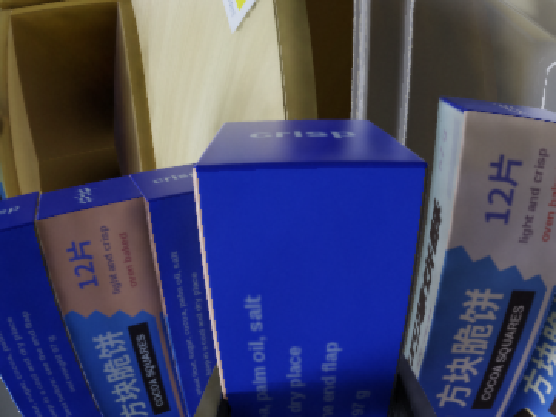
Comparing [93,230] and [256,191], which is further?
[93,230]

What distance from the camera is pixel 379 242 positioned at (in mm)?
83

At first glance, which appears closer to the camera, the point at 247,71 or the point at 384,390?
the point at 384,390

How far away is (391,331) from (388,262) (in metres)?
0.020

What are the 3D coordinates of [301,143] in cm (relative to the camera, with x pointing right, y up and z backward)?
(0.5, 1.5, -9.2)

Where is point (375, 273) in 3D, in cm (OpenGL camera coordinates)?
(2.1, -1.4, -8.6)

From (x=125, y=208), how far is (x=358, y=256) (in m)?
0.138

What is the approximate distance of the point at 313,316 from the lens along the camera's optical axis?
0.294 ft

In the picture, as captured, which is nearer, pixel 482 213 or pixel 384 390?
pixel 384 390

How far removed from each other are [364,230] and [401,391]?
5.1cm

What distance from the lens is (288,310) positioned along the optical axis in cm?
8.9

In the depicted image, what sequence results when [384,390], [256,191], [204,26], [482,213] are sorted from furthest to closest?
[204,26] > [482,213] > [384,390] > [256,191]

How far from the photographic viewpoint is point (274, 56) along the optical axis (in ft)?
0.496

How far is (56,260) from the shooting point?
0.176 m

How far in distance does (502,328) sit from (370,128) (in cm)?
11.1

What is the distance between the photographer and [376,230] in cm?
8.2

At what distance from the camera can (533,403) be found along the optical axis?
16.5cm

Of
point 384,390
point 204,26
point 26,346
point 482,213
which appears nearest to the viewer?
point 384,390

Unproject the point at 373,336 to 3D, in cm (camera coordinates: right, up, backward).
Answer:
(2.3, -3.0, -9.2)

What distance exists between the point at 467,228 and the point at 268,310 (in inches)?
3.57

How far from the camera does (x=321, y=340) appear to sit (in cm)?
9.2

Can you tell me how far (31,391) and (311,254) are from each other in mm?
196

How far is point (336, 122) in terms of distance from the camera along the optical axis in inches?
4.78
